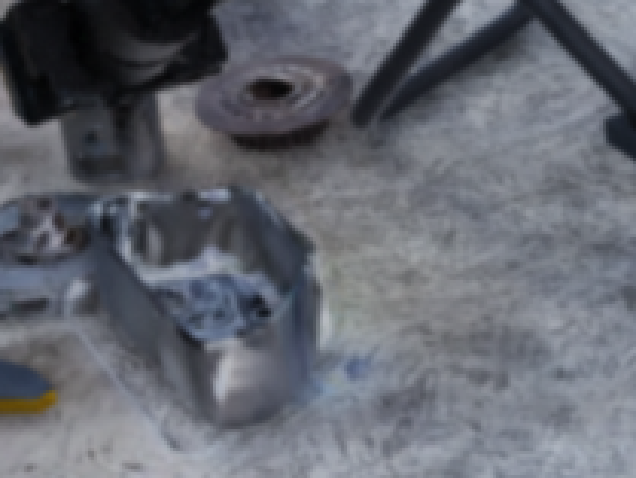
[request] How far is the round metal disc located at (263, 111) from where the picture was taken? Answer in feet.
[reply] around 4.6ft
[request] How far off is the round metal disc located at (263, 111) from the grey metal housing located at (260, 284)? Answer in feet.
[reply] around 0.5ft
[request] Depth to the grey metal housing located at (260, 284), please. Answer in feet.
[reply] around 4.2ft
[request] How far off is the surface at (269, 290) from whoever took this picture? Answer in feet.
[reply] around 4.2ft
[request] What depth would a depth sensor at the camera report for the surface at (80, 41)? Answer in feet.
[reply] around 4.2ft
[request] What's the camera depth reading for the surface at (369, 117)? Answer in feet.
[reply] around 4.5ft
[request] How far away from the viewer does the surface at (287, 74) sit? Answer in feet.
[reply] around 4.7ft
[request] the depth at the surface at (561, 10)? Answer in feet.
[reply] around 4.1ft
